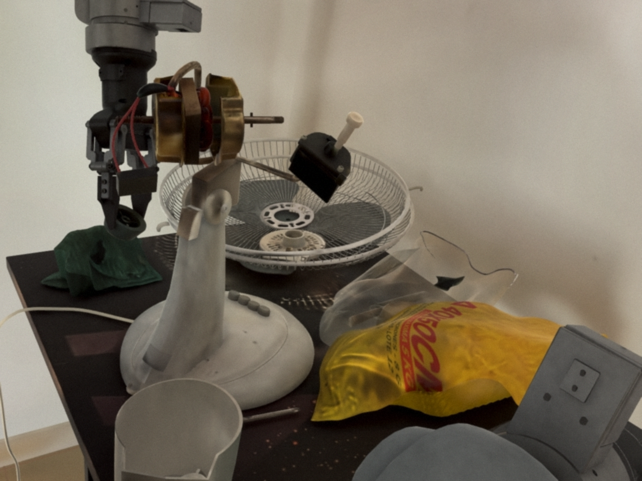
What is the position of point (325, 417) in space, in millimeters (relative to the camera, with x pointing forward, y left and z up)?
(679, -5, -195)

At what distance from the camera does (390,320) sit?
76.9 cm

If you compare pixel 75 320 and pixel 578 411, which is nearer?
pixel 578 411

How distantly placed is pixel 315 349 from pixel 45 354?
1.080 ft

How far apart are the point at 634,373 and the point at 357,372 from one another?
444mm

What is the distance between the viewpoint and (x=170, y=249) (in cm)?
100.4

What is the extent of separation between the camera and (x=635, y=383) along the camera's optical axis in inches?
10.57

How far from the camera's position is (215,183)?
64.0 cm

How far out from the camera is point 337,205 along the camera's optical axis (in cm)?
111.2

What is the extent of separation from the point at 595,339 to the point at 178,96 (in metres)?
0.443

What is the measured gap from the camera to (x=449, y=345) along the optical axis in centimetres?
68.4

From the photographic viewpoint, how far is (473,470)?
0.231m

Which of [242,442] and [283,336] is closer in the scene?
[242,442]

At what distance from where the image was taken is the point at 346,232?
3.438ft

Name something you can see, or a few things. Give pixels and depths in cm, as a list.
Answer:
- white fan stand (206, 342): 70.0 cm
- motor (198, 142): 59.9 cm
- white wire fan grille (290, 227): 103.4 cm
- wire guard (244, 258): 87.4 cm
- yellow plastic bag (424, 361): 68.7 cm
- green cloth (113, 264): 88.3 cm

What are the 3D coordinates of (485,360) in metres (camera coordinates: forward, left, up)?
(0.661, -0.176, -0.128)

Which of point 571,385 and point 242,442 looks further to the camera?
point 242,442

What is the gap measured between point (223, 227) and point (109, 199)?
0.419 ft
